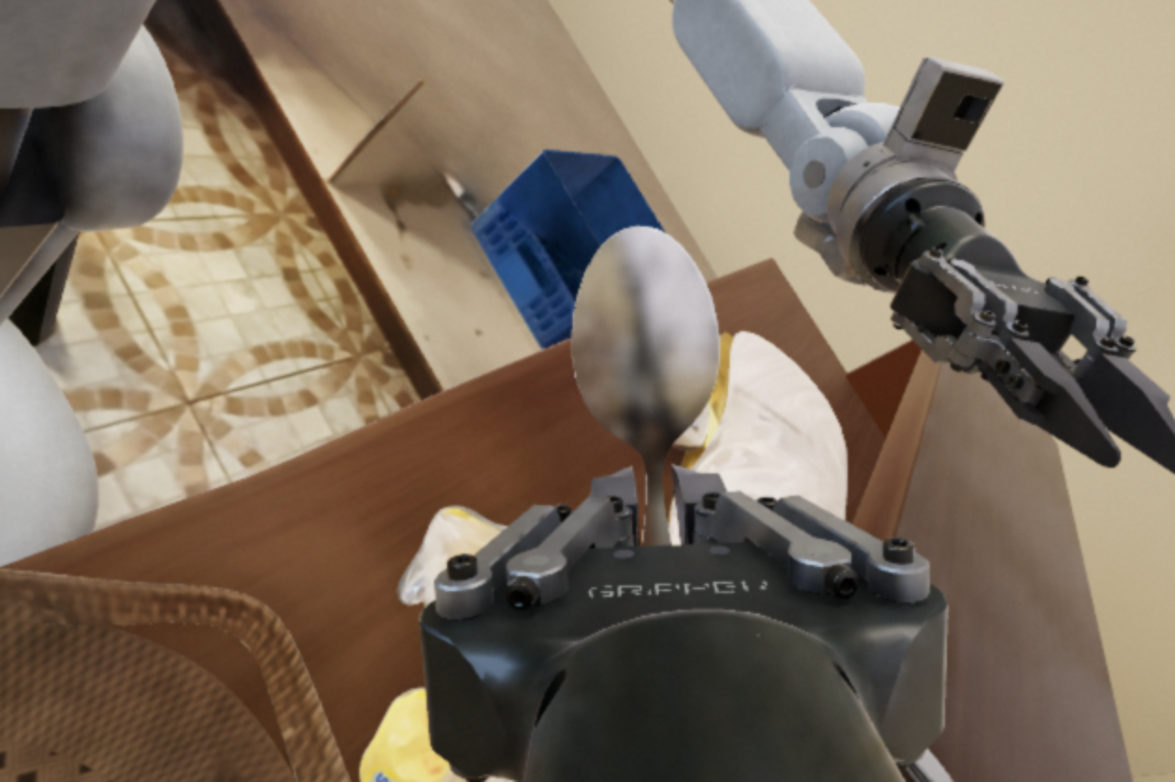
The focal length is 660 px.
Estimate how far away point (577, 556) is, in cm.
13.4
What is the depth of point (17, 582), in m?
0.358
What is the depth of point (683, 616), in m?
0.089
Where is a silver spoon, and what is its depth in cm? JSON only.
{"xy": [653, 304], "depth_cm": 18.1}
